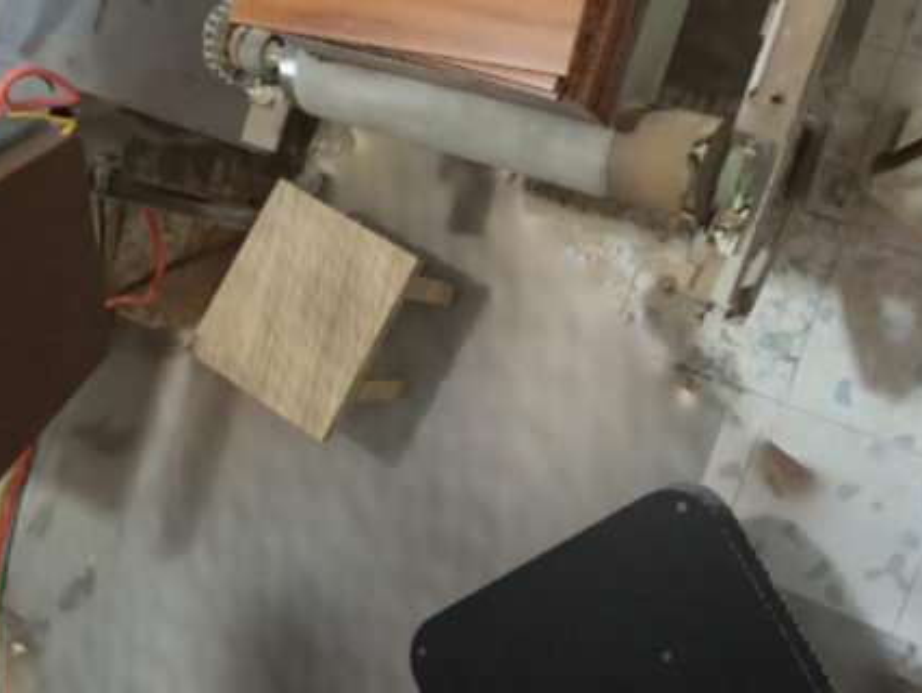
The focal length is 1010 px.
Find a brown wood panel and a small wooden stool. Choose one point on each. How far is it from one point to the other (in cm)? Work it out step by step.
Brown wood panel: pixel (520, 76), depth: about 89.5 cm
Small wooden stool: pixel (314, 362), depth: about 160.1 cm
Difference in the image plane: about 42.4 cm
Depth difference = 160.1 - 89.5 = 70.6 cm
Distance = sqrt(difference in the image plane^2 + depth difference^2) = sqrt(42.4^2 + 70.6^2) = 82.4 cm
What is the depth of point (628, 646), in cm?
129.7
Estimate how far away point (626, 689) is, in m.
1.297
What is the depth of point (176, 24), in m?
1.502
